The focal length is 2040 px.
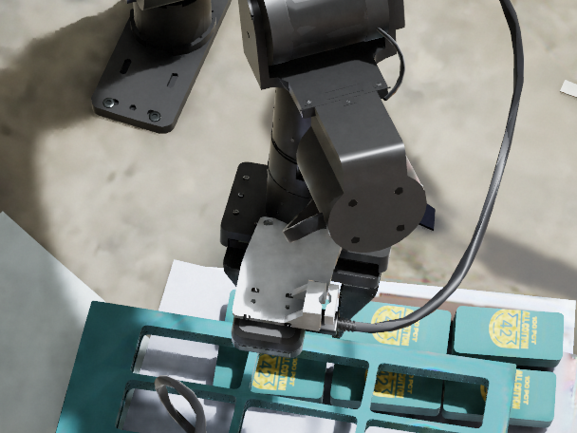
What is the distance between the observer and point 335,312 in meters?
1.18

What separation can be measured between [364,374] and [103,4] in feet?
1.35

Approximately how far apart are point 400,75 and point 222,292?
0.45 m

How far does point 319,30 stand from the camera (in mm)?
1100

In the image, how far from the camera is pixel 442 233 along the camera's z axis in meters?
1.57

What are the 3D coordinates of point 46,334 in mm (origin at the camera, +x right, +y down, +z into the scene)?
(-180, 88, 1516)

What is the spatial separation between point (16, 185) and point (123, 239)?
9.8 centimetres

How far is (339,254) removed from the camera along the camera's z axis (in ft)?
3.92

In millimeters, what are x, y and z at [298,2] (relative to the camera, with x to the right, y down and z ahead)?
(5, -114, 1091)

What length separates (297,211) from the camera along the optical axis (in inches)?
47.03

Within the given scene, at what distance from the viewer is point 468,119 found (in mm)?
1623

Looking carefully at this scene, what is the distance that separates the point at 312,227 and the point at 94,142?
529 mm

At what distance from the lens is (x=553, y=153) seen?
1.61 metres

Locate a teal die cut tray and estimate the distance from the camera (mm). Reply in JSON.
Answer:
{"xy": [495, 412], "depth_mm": 1407}

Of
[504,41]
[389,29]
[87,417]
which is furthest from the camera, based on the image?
[504,41]

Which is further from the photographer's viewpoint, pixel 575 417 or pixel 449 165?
pixel 449 165

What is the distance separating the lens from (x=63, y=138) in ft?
5.28
